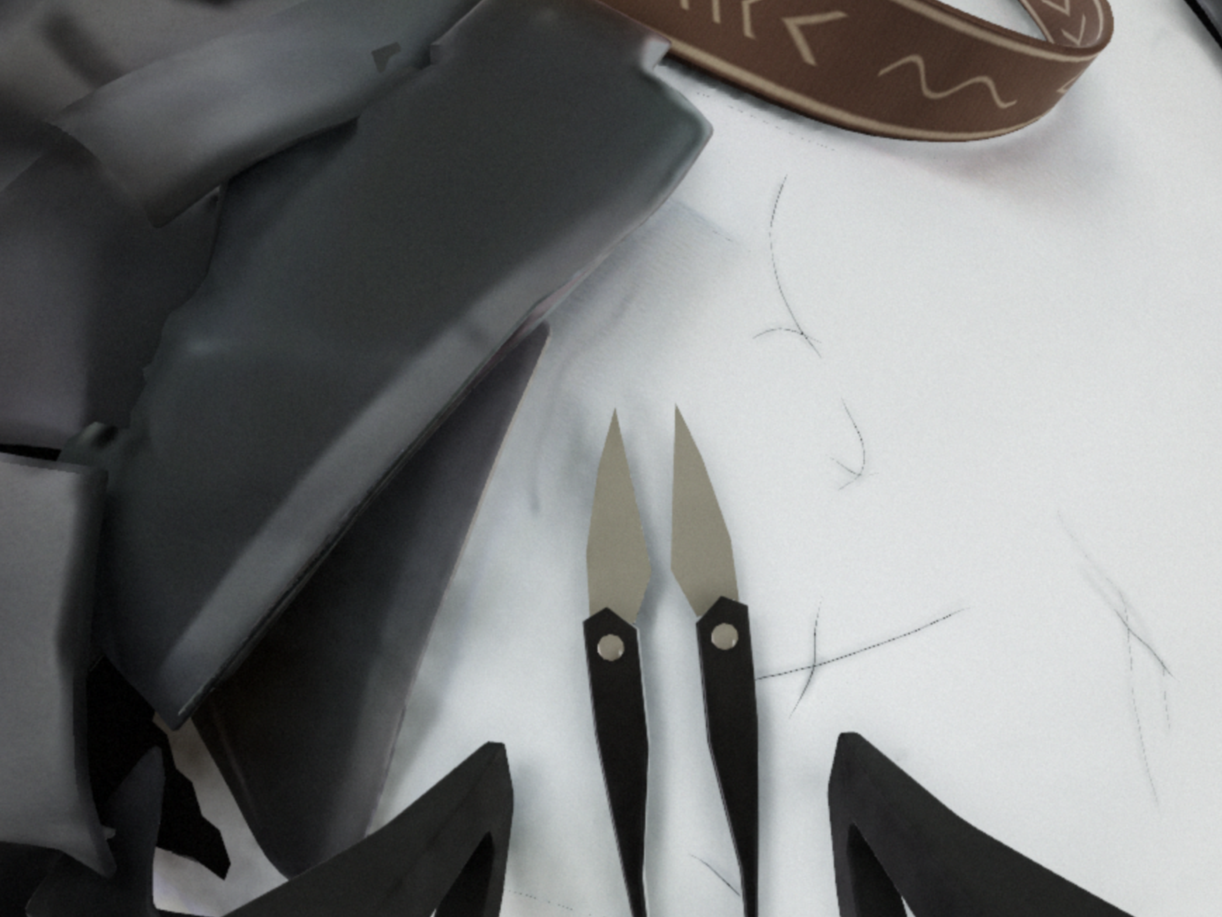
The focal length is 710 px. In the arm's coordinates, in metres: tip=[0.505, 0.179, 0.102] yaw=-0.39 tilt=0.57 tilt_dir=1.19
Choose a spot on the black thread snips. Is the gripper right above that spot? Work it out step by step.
Black thread snips: at (623, 588)
Going straight down, the gripper lands at: (670, 763)
Gap right in the image ≈ -0.008 m
Gap up in the image ≈ 0.029 m
Image right, in the arm's axes = (cos(yaw), sin(yaw)) = (cos(-0.39), sin(-0.39)) = (0.925, -0.380)
Image up, in the arm's axes = (-sin(yaw), cos(yaw)) = (0.380, 0.925)
Move = gap right × image right + gap up × image up = -0.008 × (0.925, -0.380) + 0.029 × (0.380, 0.925) = (0.004, 0.030) m
Goal = tip + move = (0.505, 0.179) + (0.004, 0.030) = (0.509, 0.209) m
Length of the move = √(0.004² + 0.030²) = 0.030 m
Lined up (within 0.02 m)? 0.030 ≥ 0.02, so no
